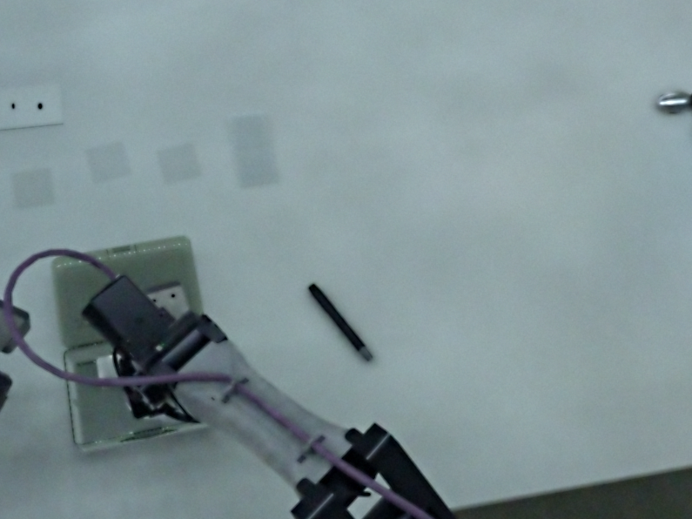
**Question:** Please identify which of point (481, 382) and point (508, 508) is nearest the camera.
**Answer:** point (481, 382)

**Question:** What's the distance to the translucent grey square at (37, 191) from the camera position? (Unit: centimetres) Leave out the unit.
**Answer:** 135

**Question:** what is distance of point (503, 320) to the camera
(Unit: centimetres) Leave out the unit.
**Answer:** 133

